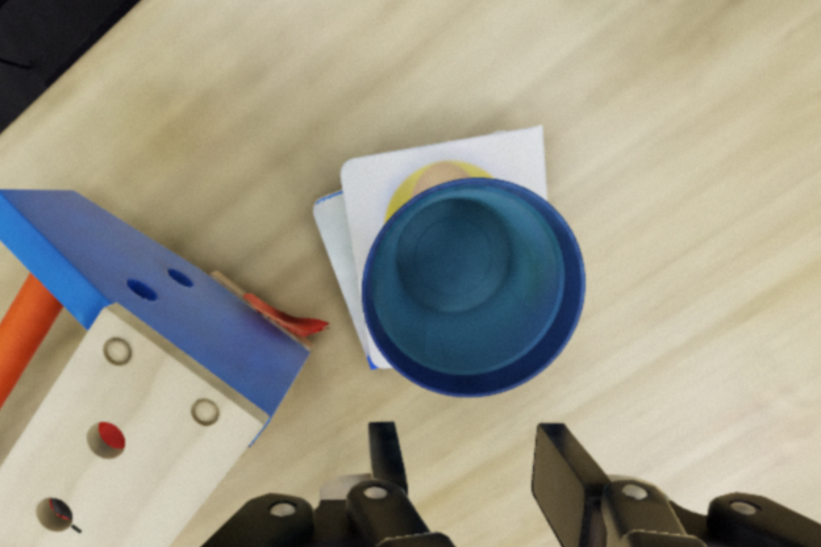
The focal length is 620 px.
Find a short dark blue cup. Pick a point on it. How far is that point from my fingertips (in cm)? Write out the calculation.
Where the fingertips would meet: pixel (463, 451), depth: about 17.1 cm
Short dark blue cup: pixel (504, 279), depth: about 28.4 cm
Forward = object depth - fingertip depth = 28.4 - 17.1 = 11.3 cm
Right of the fingertips: about 3.9 cm
Down from the fingertips: about -6.3 cm
Total distance = sqrt(forward^2 + right^2 + down^2) = sqrt(11.3^2 + 3.9^2 + (-6.3)^2) = 13.5 cm
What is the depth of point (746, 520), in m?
0.11
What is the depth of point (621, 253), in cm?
31.0
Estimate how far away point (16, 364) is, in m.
0.28
